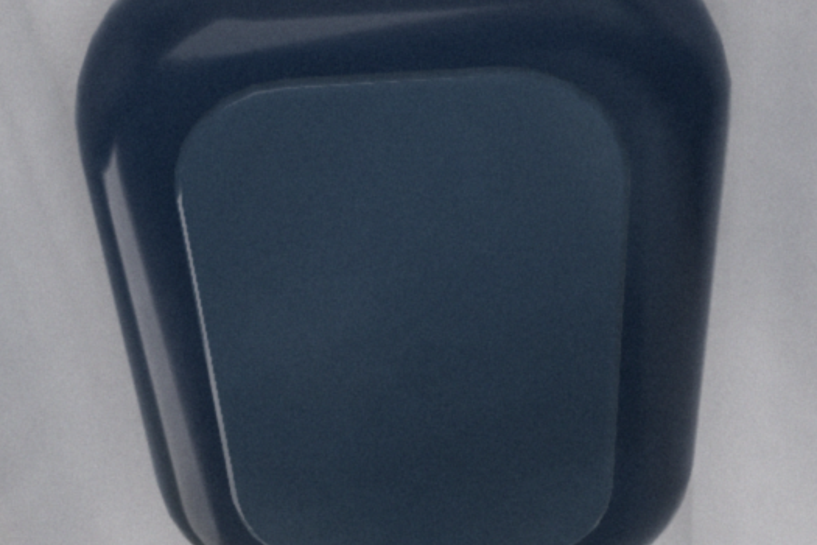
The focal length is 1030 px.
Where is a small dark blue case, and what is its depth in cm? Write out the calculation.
Location: (291, 117)
Edge pixels: (99, 241), (718, 228)
Span in the image = √((718 - 99)² + (241 - 228)²) = 619 px
Real span ≈ 4.5 cm
Distance from the camera = focal length × real span / span in the image = 1030 × 4.5 / 619 = 7.5 cm
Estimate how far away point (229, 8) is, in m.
0.067
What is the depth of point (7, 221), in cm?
9.4
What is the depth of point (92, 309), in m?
0.106
